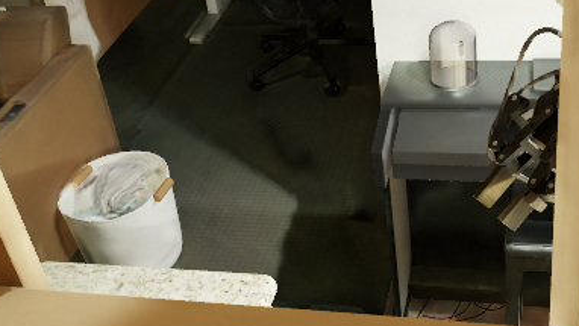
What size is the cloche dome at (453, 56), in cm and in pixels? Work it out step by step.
Physical size ≈ 18.0 cm
Endpoints: (453, 20), (453, 87)
Apparent size = 87 − 20 = 67 px
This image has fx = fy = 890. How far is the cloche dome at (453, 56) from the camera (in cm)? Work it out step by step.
Depth = focal length × physical size ÷ apparent size = 890 × 18.0 ÷ 67 = 239.1 cm
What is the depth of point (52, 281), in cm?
173.1
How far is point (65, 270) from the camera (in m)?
1.751
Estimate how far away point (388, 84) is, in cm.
252.0
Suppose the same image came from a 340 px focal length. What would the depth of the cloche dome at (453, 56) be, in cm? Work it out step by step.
Depth = focal length × physical size ÷ apparent size = 340 × 18.0 ÷ 67 = 91.3 cm
